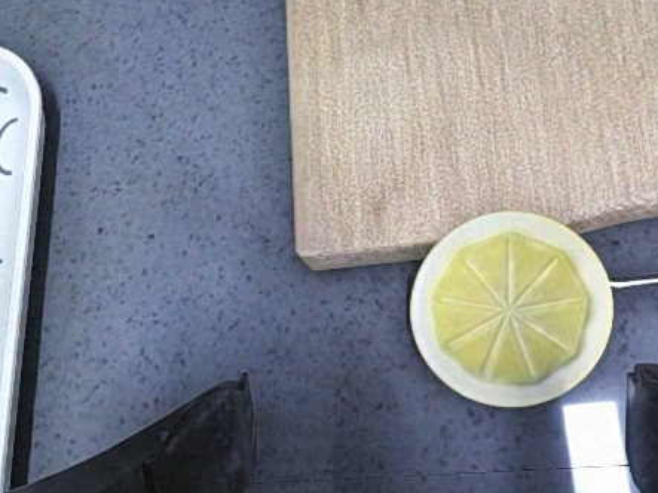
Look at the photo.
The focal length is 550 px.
further back: the yellow lemon slice @ (553, 317) or point (254, 345) - point (254, 345)
farther item, point (361, 248) vs point (213, 426) - point (361, 248)
the yellow lemon slice @ (553, 317) to point (262, 409) straight line - 94 mm
point (269, 348) to point (449, 184) straight line - 77 mm
range point (370, 272) to point (213, 426) - 91 mm
camera-to-point (449, 184) distance - 167 mm
